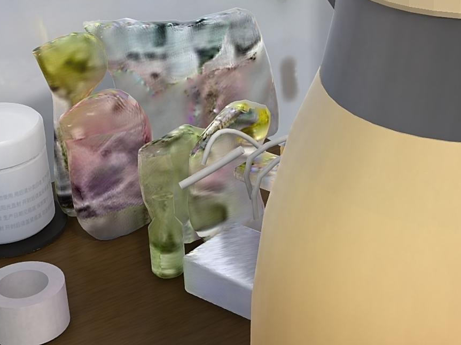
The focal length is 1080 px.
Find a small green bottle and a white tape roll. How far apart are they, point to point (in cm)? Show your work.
Small green bottle: at (164, 227), depth ≈ 71.0 cm
White tape roll: at (34, 310), depth ≈ 65.3 cm
Difference in the image plane ≈ 8.7 cm
Depth difference = 71.0 − 65.3 = 5.7 cm
Straight-line distance = √(difference in the image plane² + depth difference²) = √(8.7² + 5.7²) = 10.4 cm
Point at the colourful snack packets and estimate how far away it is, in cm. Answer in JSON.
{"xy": [103, 187], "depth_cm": 75.5}
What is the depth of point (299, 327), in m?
0.355
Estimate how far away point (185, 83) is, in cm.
83.8
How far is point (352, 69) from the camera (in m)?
0.335
